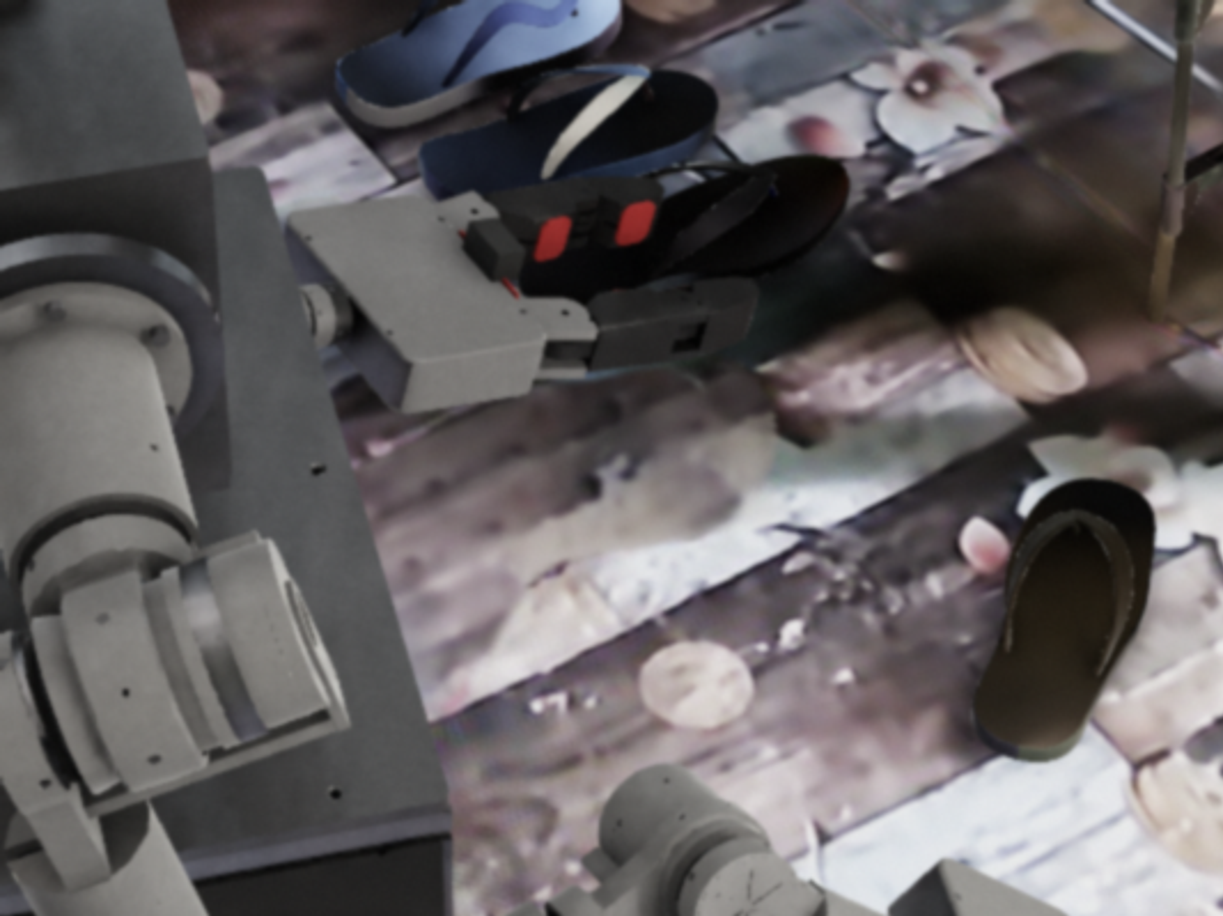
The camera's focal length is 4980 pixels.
Q: Where along the depth axis is the dark flip flop at pixel (1093, 559), counting from the camera?
A: The dark flip flop at pixel (1093, 559) is at a depth of 3.35 metres.
Q: What's the actual width across the dark flip flop at pixel (1093, 559)?
A: The real width of the dark flip flop at pixel (1093, 559) is roughly 0.09 metres.
